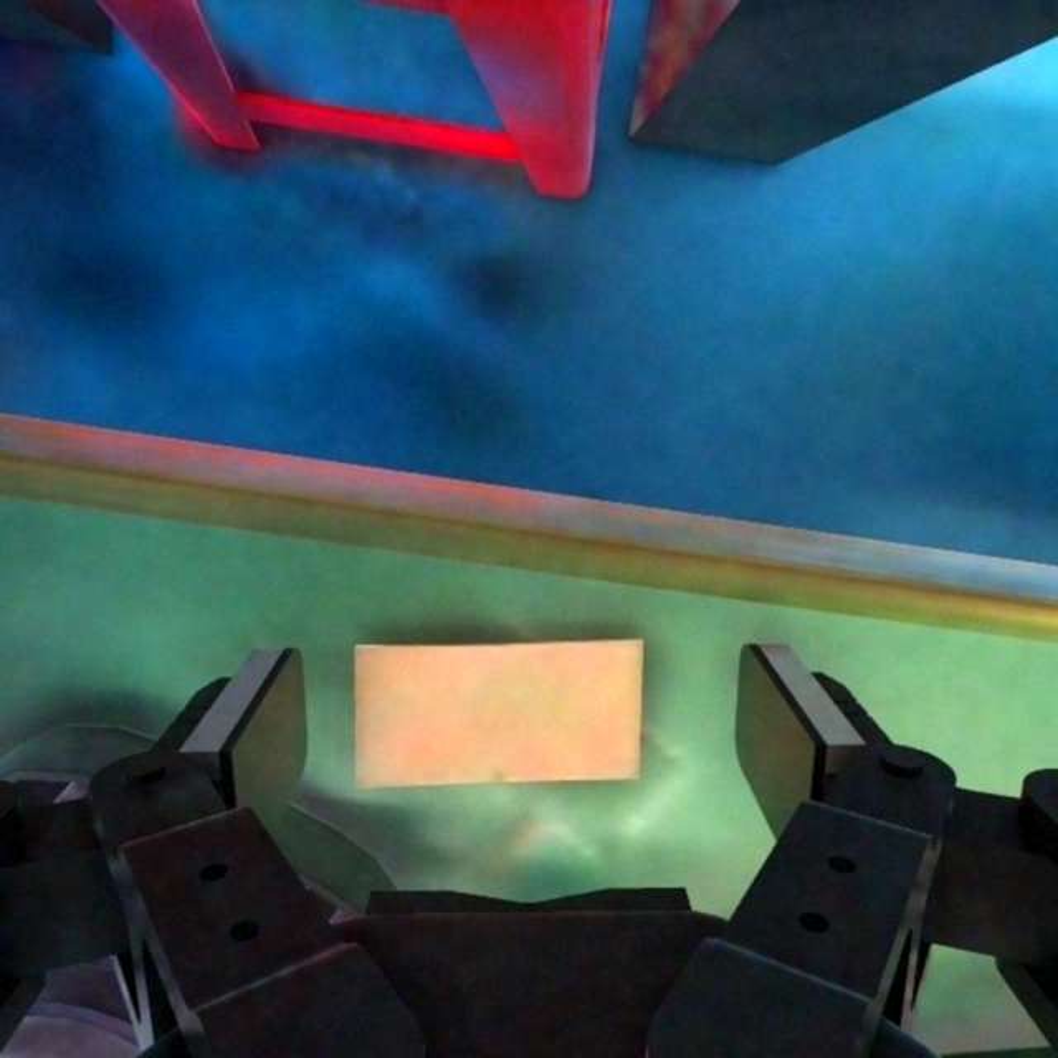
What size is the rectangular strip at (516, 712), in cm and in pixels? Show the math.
Actual span ~ 5.1 cm
Opposite edges: (355, 716), (641, 710)
Span in the image = sqrt((641 - 355)**2 + (716 - 710)**2) = 286 px
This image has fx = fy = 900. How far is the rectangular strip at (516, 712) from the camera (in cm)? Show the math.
Distance = focal length * actual span / span in the image = 900 * 5.1 / 286 = 16.0 cm
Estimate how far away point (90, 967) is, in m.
0.152
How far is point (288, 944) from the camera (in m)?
0.071
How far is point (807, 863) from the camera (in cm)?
8.1
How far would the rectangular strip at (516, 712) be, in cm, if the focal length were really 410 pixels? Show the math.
Distance = focal length * actual span / span in the image = 410 * 5.1 / 286 = 7.3 cm
